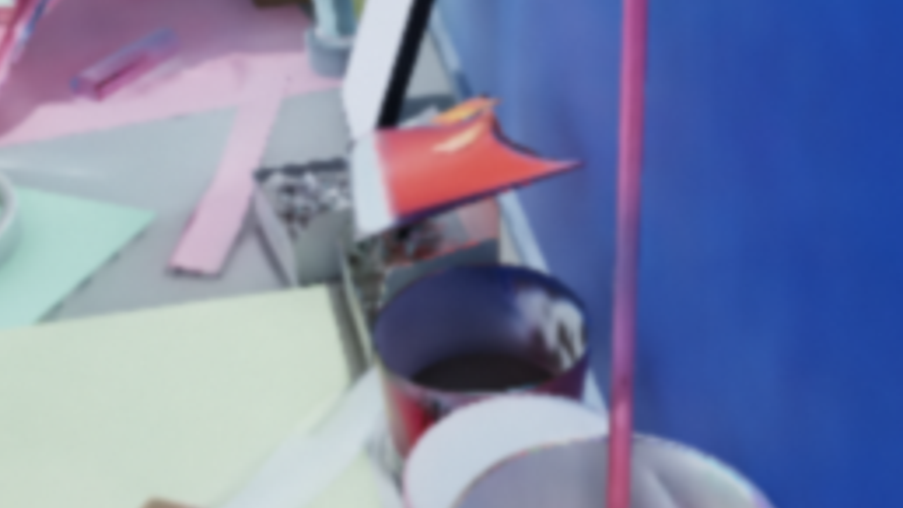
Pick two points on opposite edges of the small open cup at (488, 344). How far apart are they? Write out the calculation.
True size ≈ 6.6 cm
Endpoints: (381, 390), (584, 304)
Apparent size = √((584 - 381)² + (390 - 304)²) = 220 px
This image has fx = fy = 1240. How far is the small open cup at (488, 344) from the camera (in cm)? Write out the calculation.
Distance = focal length · true size / apparent size = 1240 · 6.6 / 220 = 37.2 cm
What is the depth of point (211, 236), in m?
0.462
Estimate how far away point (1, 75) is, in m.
0.507
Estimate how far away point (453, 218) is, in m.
0.440
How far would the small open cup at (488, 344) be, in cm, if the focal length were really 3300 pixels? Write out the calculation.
Distance = focal length · true size / apparent size = 3300 · 6.6 / 220 = 99.0 cm
